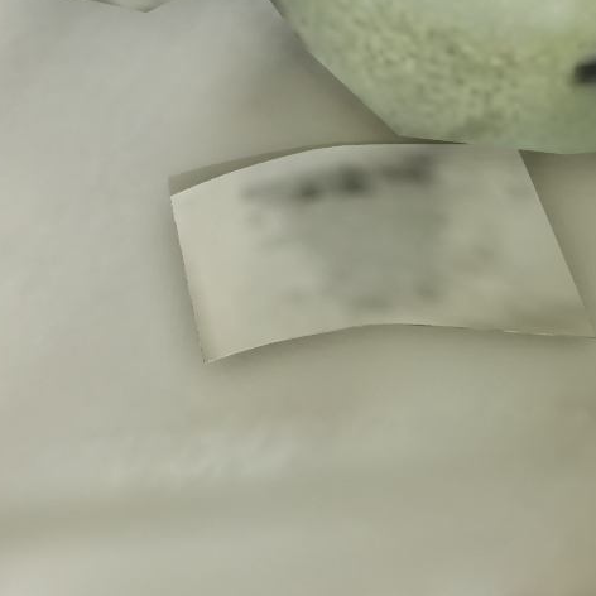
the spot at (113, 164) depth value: 28.0 cm
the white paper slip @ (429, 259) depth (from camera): 25.6 cm
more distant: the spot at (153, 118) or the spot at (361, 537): the spot at (153, 118)
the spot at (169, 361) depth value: 26.3 cm
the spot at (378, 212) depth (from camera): 26.1 cm
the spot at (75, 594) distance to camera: 25.1 cm
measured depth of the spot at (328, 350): 25.7 cm
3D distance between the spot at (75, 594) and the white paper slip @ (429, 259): 7.2 cm
